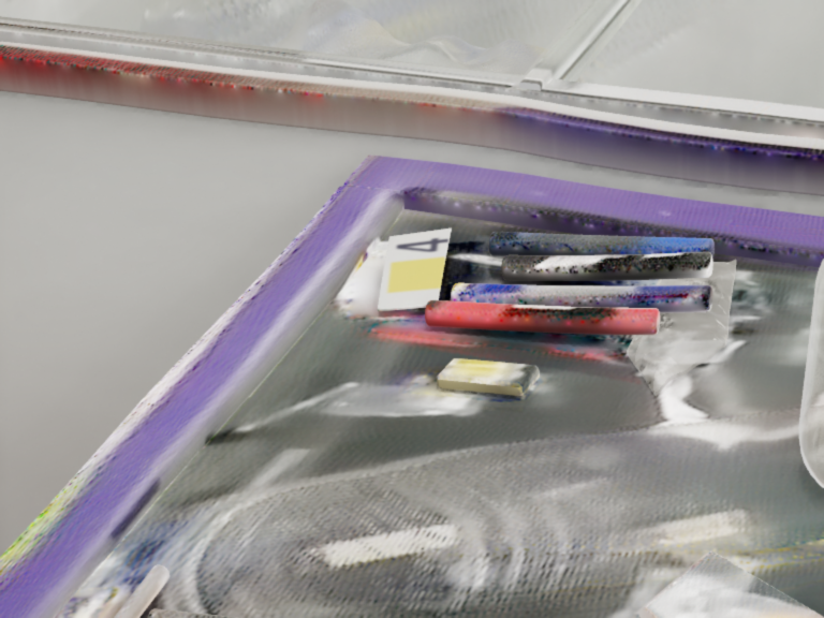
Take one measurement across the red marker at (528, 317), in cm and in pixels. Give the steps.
Physical span ≈ 15.0 cm
Endpoints: (424, 314), (659, 322)
Apparent span = √((659 - 424)² + (322 - 314)²) = 235 px
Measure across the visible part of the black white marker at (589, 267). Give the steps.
Physical span ≈ 13.8 cm
Endpoints: (501, 269), (712, 265)
Apparent span = √((712 - 501)² + (269 - 265)²) = 211 px
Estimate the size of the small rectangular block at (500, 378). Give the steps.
Physical span ≈ 5.8 cm
Endpoints: (439, 373), (535, 381)
Apparent span = √((535 - 439)² + (381 - 373)²) = 96 px
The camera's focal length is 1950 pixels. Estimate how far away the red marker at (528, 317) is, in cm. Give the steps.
Depth = focal length × physical span / apparent span = 1950 × 15.0 / 235 = 124.5 cm
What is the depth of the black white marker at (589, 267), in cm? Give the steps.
Depth = focal length × physical span / apparent span = 1950 × 13.8 / 211 = 127.5 cm
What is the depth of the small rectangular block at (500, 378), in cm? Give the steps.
Depth = focal length × physical span / apparent span = 1950 × 5.8 / 96 = 117.8 cm
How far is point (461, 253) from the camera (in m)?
1.32
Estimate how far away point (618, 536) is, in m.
1.06
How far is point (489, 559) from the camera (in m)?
1.05
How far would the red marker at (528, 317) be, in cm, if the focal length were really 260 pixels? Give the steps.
Depth = focal length × physical span / apparent span = 260 × 15.0 / 235 = 16.6 cm
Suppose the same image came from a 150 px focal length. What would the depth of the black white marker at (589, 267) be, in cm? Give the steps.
Depth = focal length × physical span / apparent span = 150 × 13.8 / 211 = 9.8 cm
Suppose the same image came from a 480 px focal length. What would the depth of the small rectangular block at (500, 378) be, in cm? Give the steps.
Depth = focal length × physical span / apparent span = 480 × 5.8 / 96 = 29.0 cm
